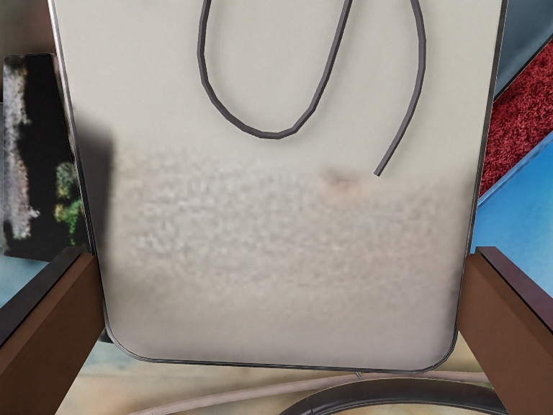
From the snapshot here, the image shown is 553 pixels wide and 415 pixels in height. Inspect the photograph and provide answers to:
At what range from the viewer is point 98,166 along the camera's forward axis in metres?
0.075

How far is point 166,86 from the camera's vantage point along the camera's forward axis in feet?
0.235

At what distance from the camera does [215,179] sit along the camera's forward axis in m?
0.076

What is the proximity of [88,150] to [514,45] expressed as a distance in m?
0.119

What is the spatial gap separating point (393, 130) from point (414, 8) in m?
0.019

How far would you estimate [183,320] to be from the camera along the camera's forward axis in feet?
0.275

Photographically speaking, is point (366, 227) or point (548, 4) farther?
point (548, 4)

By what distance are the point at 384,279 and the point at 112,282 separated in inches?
2.04

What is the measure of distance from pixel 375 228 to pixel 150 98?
0.046 meters

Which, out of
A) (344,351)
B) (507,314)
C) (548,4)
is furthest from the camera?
(548,4)

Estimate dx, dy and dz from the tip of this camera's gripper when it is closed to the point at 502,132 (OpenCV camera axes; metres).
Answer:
(0.070, -0.039, 0.050)

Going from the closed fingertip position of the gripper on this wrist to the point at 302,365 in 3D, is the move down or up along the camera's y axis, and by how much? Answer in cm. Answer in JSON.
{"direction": "down", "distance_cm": 1.7}

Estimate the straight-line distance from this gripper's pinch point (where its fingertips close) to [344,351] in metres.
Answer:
0.019

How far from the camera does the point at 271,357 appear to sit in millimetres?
86

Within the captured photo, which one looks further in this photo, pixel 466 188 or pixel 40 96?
pixel 40 96

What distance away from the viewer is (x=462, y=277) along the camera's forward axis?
81 mm

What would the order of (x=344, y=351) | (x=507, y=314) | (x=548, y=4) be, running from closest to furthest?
(x=507, y=314) → (x=344, y=351) → (x=548, y=4)

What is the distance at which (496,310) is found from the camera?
0.226 ft

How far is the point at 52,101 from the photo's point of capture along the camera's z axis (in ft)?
0.414

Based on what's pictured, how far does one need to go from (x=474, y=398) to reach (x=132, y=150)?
0.148m

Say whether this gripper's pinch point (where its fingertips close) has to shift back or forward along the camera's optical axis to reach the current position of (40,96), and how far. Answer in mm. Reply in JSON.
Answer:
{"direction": "forward", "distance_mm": 41}

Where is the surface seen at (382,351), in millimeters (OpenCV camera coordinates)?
(21, 29, 86)

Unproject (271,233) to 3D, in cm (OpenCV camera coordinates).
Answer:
(-0.1, 0.5, 7.9)

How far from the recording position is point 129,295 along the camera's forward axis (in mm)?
82

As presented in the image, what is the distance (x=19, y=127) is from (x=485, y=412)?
0.184 metres

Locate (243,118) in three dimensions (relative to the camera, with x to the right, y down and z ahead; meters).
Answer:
(-0.006, -0.015, 0.073)
